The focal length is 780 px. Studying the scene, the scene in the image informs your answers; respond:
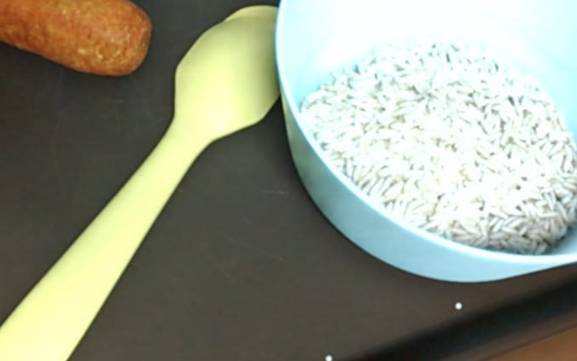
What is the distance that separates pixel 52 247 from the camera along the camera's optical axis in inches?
8.85

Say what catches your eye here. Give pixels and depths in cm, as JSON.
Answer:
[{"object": "orange carrot", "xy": [17, 4], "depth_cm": 23.3}, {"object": "pale yellow spoon", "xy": [31, 346], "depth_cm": 20.5}]

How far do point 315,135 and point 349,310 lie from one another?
0.175 feet

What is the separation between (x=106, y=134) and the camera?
24.4 centimetres

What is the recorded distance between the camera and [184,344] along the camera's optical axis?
217 millimetres

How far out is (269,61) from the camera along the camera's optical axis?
25.5cm

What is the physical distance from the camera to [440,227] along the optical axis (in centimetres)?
22.7

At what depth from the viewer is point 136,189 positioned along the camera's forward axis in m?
0.232

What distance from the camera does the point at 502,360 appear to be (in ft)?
0.772

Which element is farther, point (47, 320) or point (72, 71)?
point (72, 71)

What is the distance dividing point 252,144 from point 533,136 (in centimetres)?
8.9

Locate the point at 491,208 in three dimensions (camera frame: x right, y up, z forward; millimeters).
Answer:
(58, -9, 234)

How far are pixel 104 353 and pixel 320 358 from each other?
0.201 feet

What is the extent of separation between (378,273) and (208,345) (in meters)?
0.056

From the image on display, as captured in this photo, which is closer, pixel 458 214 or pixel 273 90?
pixel 458 214

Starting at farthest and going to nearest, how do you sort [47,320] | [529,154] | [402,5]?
1. [402,5]
2. [529,154]
3. [47,320]

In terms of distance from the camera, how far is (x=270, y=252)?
9.23 inches

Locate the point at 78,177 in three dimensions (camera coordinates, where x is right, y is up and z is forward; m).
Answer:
(-0.064, 0.001, 0.236)
